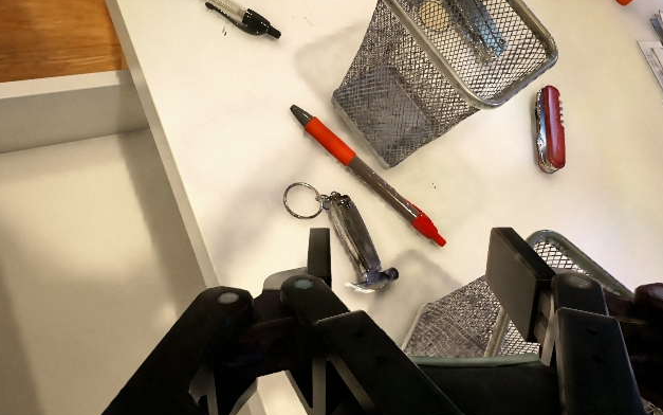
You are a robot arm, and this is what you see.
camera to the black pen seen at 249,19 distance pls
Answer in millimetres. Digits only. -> 335
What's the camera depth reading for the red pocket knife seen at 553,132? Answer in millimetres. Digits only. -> 413
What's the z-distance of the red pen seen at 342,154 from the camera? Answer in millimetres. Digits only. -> 322
